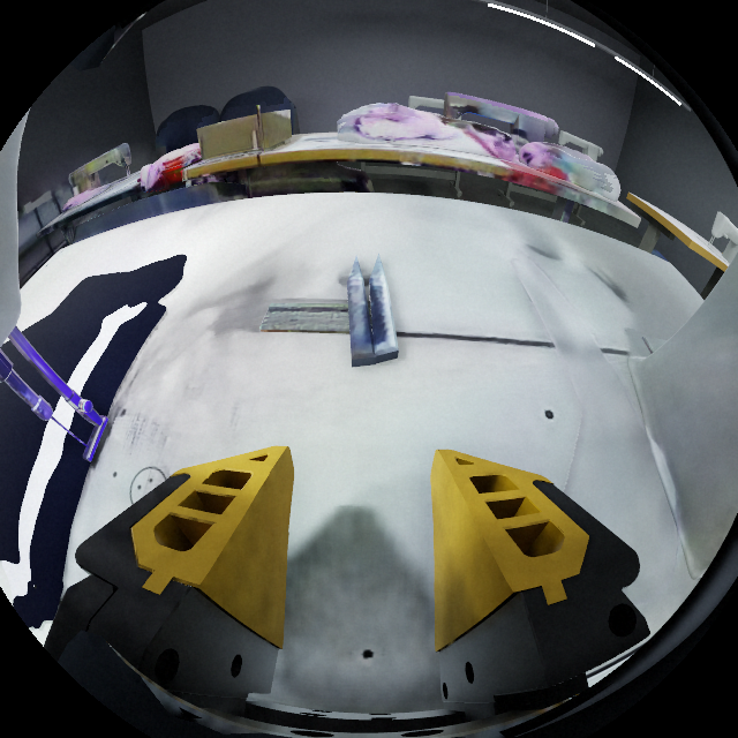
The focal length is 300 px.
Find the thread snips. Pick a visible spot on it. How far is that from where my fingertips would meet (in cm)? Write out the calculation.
Where the fingertips would meet: at (362, 458), depth ≈ 9.2 cm
Thread snips: at (369, 353), depth ≈ 14.4 cm
Ahead = object depth - fingertip depth = 14.4 - 9.2 = 5.2 cm
Right of the fingertips ≈ 0.2 cm
Down from the fingertips ≈ -3.6 cm
Total distance = √(ahead² + right² + down²) = √(5.2² + 0.2² + (-3.6)²) = 6.3 cm
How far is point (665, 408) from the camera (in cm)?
11.0
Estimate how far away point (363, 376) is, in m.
0.145
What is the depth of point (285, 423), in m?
0.127
